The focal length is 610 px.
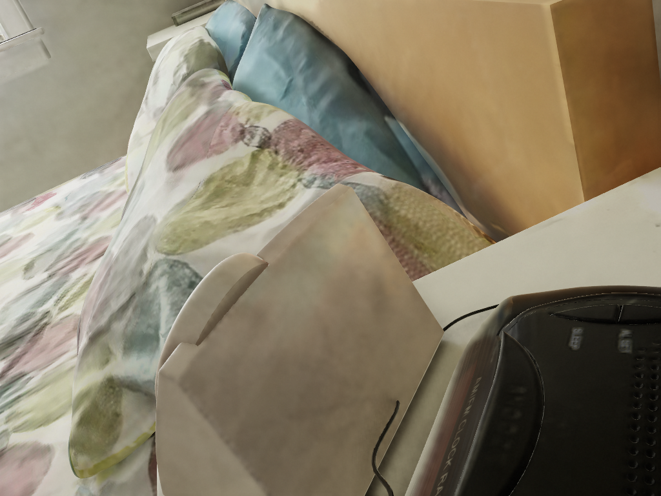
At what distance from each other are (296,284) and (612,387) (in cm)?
9.6

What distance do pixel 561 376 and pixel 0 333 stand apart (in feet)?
3.172

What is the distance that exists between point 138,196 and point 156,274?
0.278 m

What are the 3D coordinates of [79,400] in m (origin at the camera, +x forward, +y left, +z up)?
(0.540, 0.222, -0.134)

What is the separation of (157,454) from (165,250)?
1.081ft

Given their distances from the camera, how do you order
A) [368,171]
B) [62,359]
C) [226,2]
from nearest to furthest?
[368,171] → [62,359] → [226,2]

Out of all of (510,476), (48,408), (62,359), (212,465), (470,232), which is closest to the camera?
(510,476)

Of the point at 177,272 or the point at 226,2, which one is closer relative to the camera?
the point at 177,272

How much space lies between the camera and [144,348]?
49.1cm

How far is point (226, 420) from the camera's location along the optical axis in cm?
16.0

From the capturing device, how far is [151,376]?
0.483m

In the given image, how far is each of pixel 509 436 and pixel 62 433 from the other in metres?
0.628

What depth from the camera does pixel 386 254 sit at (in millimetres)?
228

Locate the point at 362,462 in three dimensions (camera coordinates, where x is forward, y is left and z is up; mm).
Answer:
(188, -10, -66)

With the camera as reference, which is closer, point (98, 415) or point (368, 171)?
point (368, 171)

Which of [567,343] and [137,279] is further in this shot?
[137,279]

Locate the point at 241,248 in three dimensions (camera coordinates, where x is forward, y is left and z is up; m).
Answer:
(0.456, 0.066, 0.000)

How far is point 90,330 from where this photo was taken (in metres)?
0.571

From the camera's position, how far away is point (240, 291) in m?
0.179

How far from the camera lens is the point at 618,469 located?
110mm

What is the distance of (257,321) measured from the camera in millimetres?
177

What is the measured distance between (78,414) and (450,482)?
48.3 cm

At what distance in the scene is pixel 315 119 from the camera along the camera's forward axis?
0.710 meters
